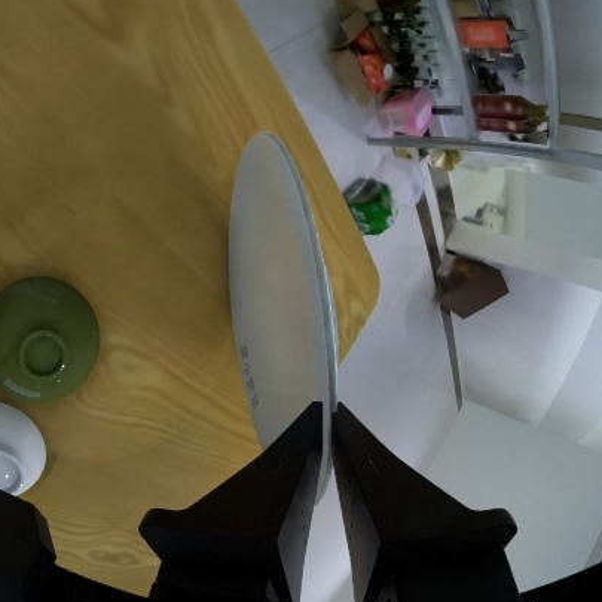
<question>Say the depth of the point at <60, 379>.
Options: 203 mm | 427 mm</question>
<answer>203 mm</answer>
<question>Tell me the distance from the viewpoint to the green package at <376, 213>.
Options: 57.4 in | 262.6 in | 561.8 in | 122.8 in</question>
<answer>57.4 in</answer>
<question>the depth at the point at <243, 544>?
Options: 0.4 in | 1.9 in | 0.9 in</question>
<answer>1.9 in</answer>
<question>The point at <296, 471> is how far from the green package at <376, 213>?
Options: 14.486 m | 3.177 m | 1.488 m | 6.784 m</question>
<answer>1.488 m</answer>
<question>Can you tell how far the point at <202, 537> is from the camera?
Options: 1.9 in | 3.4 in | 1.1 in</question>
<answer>1.9 in</answer>
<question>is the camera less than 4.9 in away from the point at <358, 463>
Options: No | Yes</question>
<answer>Yes</answer>
